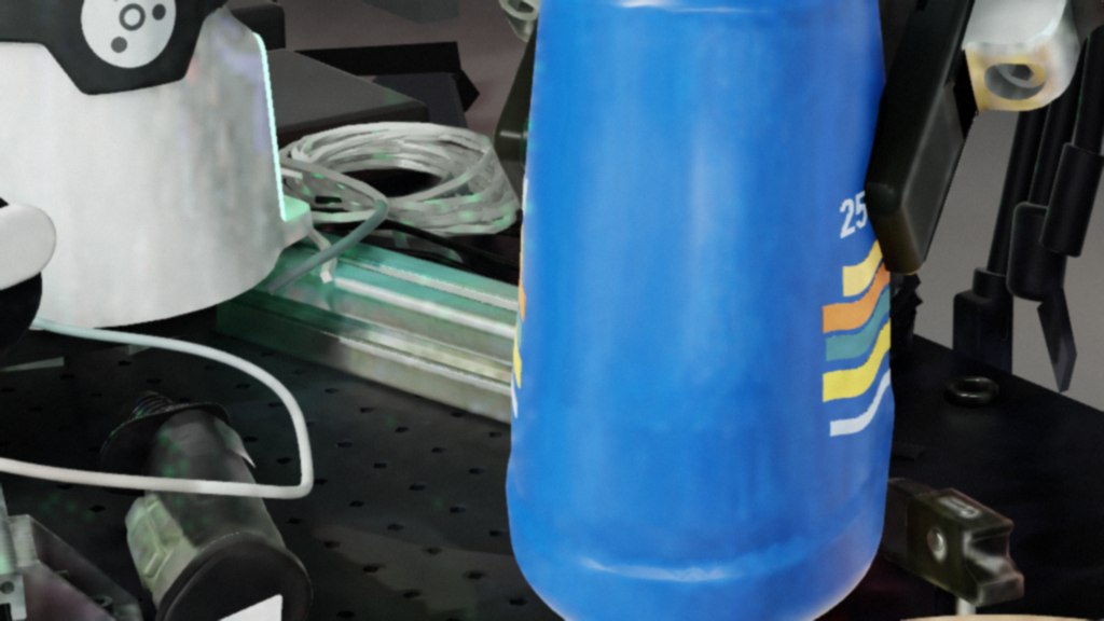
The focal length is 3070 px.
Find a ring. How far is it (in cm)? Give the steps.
Pixel: (977, 394)
Edges: (943, 392), (998, 392)
Size in the image = 998 - 943 = 55 px
Actual size ≈ 2.1 cm
Distance = focal length × actual size / size in the image = 3070 × 2.1 / 55 = 117.2 cm
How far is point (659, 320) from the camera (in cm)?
38.5
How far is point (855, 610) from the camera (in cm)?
102.1
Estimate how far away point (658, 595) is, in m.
0.397
